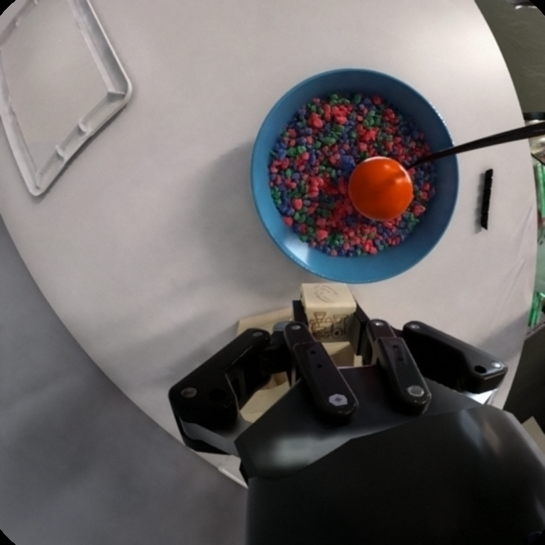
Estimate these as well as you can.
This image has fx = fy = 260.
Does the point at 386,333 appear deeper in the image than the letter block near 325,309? No
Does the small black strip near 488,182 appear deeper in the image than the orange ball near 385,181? Yes
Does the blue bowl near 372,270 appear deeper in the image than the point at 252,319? No
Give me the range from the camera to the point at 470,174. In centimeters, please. 22.5 centimeters
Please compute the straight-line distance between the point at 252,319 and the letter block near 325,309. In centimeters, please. 17.2 centimeters
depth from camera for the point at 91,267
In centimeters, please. 28.7 centimeters
